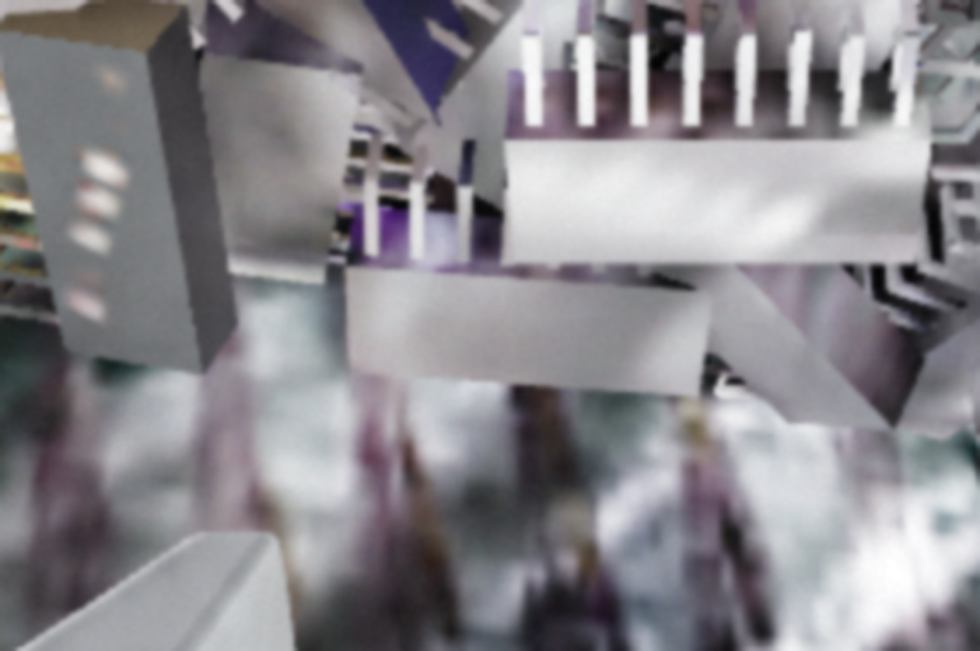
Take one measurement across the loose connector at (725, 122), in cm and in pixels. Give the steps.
Physical span ≈ 2.1 cm
Edge pixels: (507, 122), (931, 122)
Span in the image = 931 − 507 = 424 px
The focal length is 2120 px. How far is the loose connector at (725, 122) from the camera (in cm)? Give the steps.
Depth = focal length × physical span / span in the image = 2120 × 2.1 / 424 = 10.5 cm
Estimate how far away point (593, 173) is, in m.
0.104
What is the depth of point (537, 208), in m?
0.106
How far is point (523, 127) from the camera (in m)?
0.103
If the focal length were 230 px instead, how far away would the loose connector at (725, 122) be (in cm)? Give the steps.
Depth = focal length × physical span / span in the image = 230 × 2.1 / 424 = 1.1 cm
